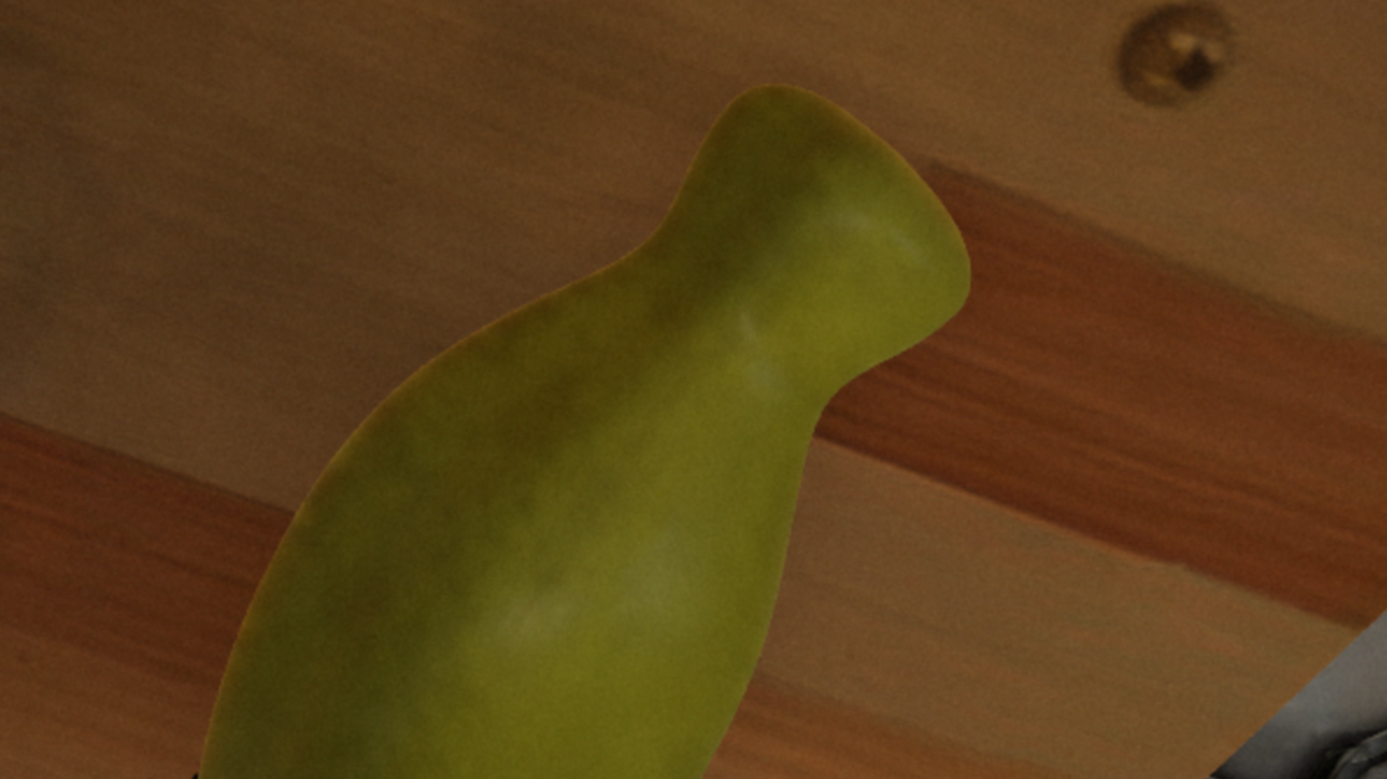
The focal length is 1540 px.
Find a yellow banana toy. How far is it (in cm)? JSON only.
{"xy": [652, 447], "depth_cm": 7.7}
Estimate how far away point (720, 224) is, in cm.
7.9
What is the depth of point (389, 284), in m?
0.139
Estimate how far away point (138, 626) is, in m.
0.170
